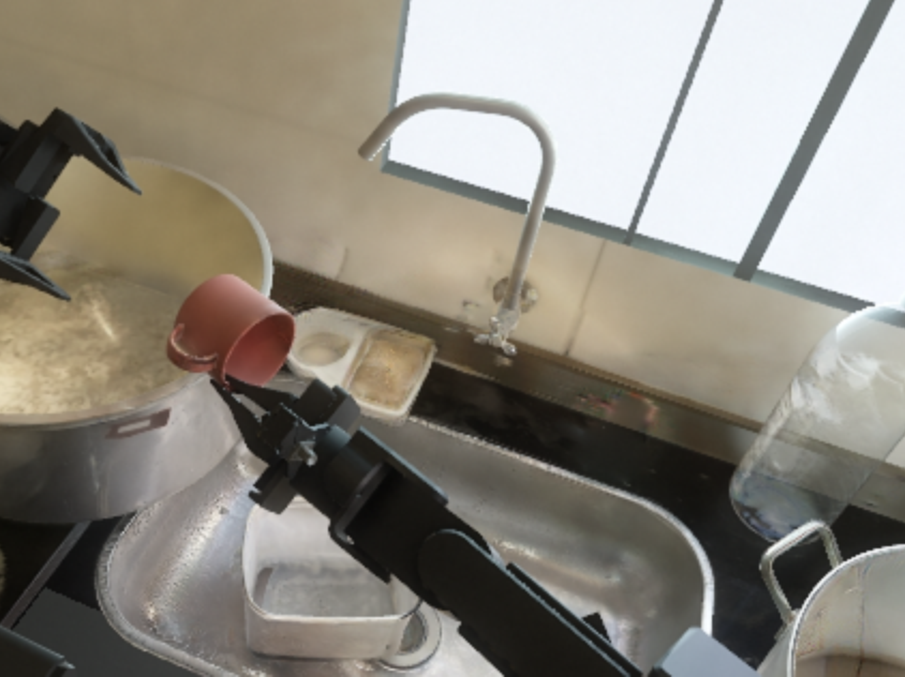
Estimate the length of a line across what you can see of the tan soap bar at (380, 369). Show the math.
True span ≈ 6.4 cm
Endpoints: (362, 361), (411, 383)
Span in the image = sqrt((411 - 362)^2 + (383 - 361)^2) = 54 px
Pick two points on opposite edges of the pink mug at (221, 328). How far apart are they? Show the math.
True span ≈ 9.7 cm
Endpoints: (180, 308), (285, 360)
Span in the image = sqrt((285 - 180)^2 + (360 - 308)^2) = 117 px
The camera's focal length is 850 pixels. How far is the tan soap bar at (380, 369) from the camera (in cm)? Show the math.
Depth = focal length * true span / span in the image = 850 * 6.4 / 54 = 100.7 cm
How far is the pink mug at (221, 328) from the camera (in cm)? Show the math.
Depth = focal length * true span / span in the image = 850 * 9.7 / 117 = 70.5 cm
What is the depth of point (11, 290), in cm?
104.1
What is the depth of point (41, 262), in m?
1.05
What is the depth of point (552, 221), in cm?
92.2
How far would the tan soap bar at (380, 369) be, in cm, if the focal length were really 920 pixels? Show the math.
Depth = focal length * true span / span in the image = 920 * 6.4 / 54 = 109.0 cm
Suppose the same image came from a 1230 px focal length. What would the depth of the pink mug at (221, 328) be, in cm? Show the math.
Depth = focal length * true span / span in the image = 1230 * 9.7 / 117 = 102.0 cm
